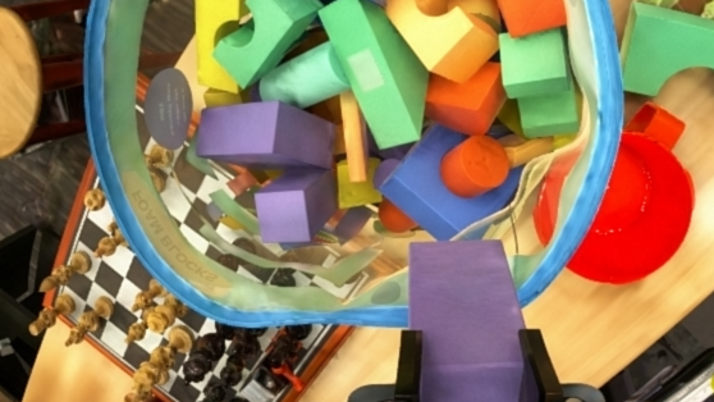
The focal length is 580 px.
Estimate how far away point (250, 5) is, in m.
0.320
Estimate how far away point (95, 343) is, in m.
0.690
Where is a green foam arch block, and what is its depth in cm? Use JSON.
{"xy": [651, 27], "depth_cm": 42.6}
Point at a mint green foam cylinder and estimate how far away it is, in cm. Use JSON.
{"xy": [319, 83], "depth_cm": 35.7}
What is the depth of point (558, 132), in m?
0.365
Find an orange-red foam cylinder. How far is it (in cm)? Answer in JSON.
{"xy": [491, 167], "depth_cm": 37.0}
